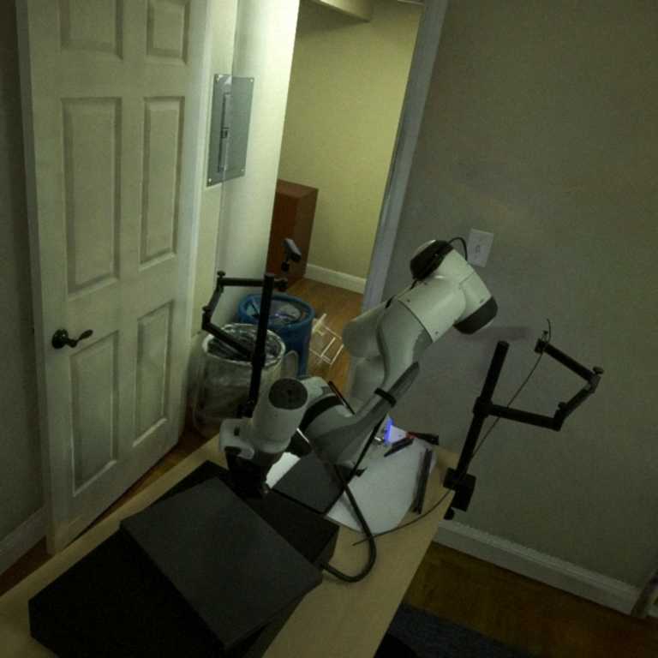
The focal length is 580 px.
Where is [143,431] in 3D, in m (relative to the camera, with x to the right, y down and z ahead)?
(-0.795, 0.439, 2.499)

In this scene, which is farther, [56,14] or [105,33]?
[105,33]

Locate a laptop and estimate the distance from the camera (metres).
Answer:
[260,580], 1.055 metres

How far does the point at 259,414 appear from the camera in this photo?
1.052m

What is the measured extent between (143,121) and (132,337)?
784 mm

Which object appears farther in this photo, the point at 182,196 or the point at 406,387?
the point at 182,196

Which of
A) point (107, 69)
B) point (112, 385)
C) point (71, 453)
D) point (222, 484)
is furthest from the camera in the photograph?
point (112, 385)

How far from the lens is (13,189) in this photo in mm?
1651

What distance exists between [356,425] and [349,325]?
0.424 meters

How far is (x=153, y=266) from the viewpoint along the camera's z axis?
2.198m

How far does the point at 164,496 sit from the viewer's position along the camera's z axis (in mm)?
1237

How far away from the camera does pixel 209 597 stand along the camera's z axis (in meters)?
1.006

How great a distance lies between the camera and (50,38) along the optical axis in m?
1.465

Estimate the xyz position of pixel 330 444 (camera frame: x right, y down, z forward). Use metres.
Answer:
(0.002, 0.209, 1.058)

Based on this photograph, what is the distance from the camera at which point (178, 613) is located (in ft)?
3.264

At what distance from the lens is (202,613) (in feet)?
3.203

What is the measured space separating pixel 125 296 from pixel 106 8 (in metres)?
0.912

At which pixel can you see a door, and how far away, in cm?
(129,124), 183.8 cm

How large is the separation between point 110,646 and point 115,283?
4.350 feet
